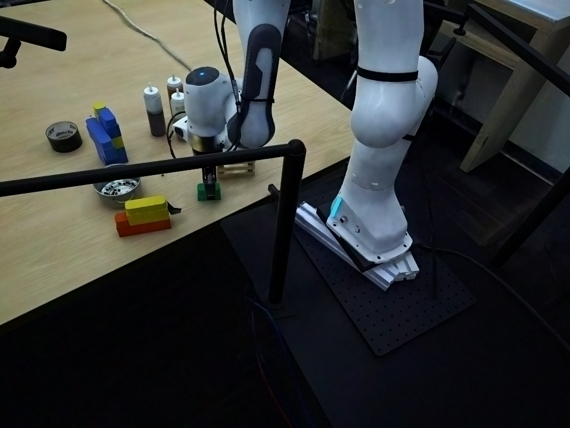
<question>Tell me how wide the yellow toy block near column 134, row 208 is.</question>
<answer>63 millimetres</answer>
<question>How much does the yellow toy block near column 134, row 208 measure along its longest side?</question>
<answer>113 millimetres</answer>
